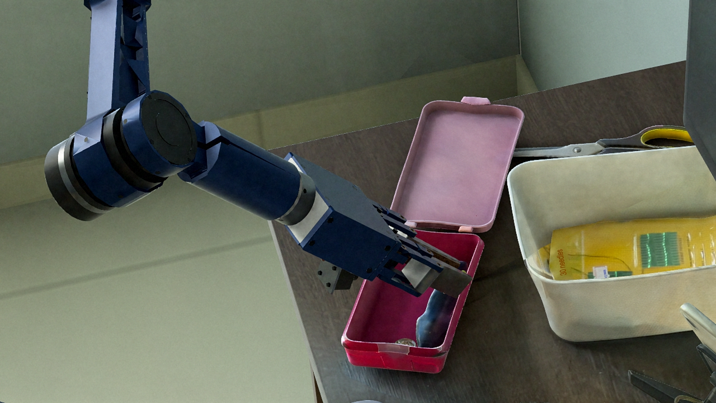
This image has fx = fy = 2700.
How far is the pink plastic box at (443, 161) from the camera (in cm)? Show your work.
Physical size: about 9.2 cm
Opposite edges: (408, 151), (505, 179)
Apparent size = sqrt((505 - 408)^2 + (179 - 151)^2) = 101 px
Depth = focal length * physical size / apparent size = 2700 * 9.2 / 101 = 245.9 cm
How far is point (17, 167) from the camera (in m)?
3.615
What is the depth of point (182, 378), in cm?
335.9
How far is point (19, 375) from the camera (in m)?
3.388
